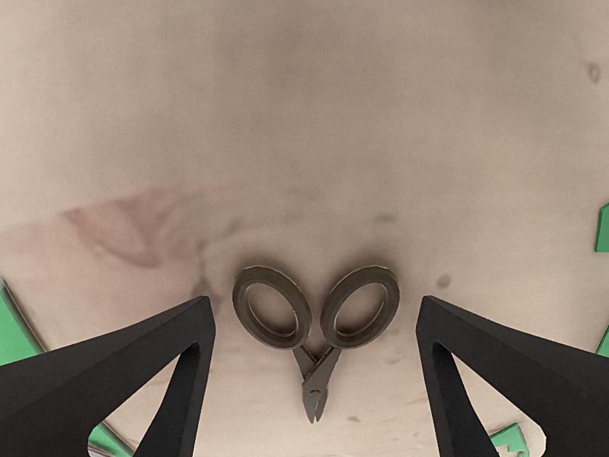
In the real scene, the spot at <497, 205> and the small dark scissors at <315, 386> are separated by 0.09 m, point to point.
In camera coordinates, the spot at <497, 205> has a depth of 0.08 m.
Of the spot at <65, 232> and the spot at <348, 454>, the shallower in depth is the spot at <65, 232>.
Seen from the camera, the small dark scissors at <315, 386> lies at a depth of 0.11 m.
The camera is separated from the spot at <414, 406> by 0.12 m.
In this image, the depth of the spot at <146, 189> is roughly 0.08 m.
